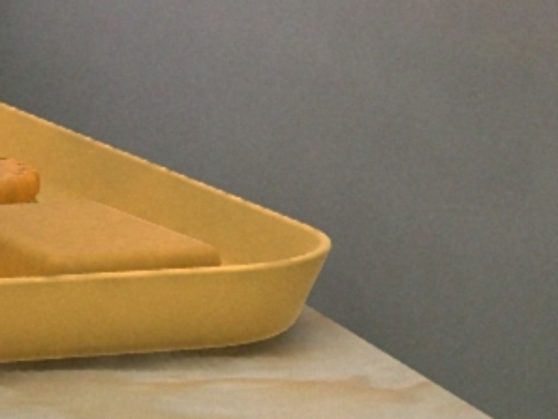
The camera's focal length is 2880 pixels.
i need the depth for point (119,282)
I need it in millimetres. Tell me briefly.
Roughly 482 mm.
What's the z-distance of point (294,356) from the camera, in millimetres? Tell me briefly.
Maybe 501 mm.
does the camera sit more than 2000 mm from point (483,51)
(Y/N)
N.
